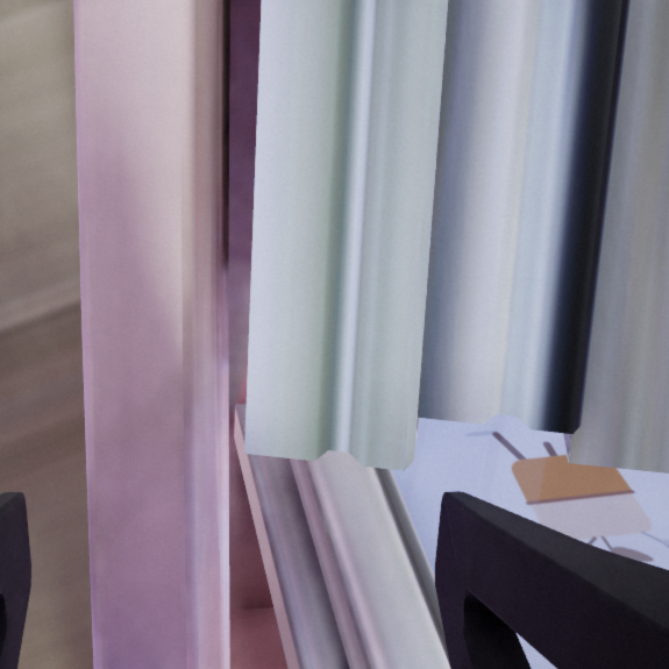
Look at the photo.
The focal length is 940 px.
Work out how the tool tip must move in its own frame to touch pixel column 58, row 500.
It's 5.5 cm to the left, 9.3 cm down and 15.8 cm forward in the gripper's frame.
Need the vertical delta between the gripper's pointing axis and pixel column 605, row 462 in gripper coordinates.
Target offset 0.7 cm up.
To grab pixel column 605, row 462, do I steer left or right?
Confirmed: right.
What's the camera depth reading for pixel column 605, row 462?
Somewhere near 13.1 cm.
